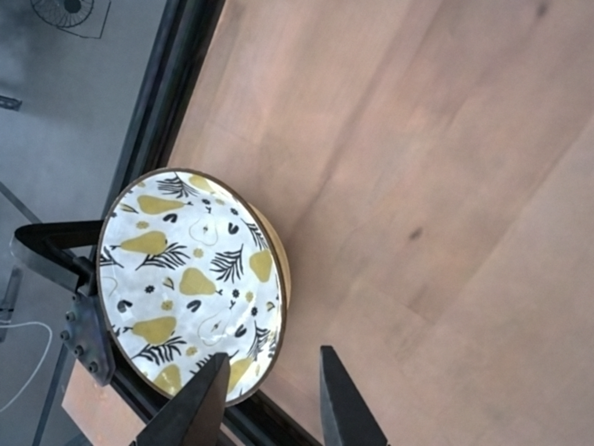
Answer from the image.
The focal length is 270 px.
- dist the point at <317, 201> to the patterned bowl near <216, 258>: 78 mm.
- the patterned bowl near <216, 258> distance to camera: 181 mm.
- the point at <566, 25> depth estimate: 114 mm.
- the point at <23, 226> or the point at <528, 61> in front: The point at <528, 61>.
